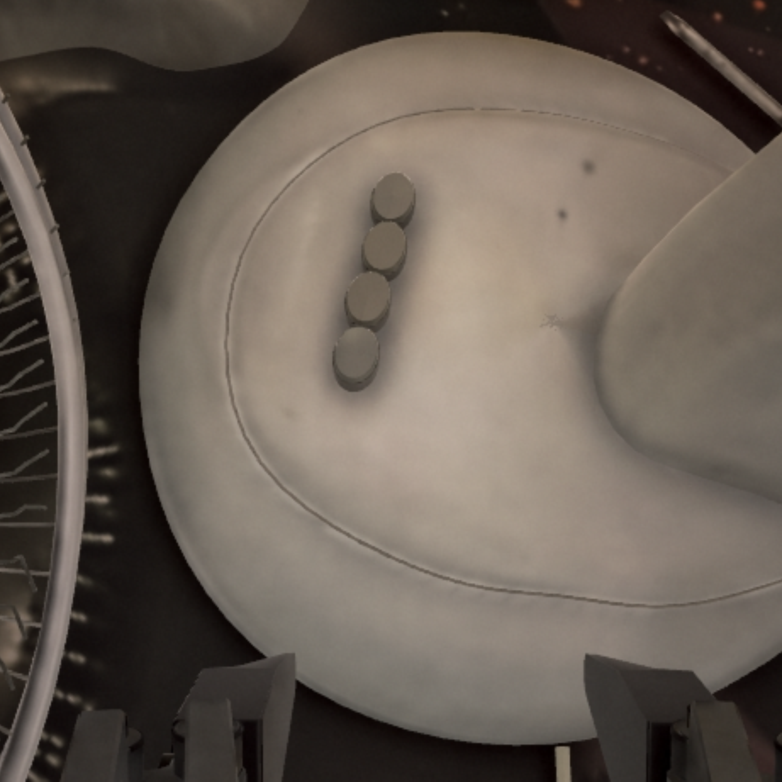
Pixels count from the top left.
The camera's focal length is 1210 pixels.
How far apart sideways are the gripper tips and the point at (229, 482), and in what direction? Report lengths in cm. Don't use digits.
Six centimetres left

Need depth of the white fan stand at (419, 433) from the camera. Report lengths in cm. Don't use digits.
Thirty-four centimetres

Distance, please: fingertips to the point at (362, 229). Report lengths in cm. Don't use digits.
Sixteen centimetres

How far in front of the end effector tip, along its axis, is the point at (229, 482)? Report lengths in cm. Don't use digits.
Eleven centimetres

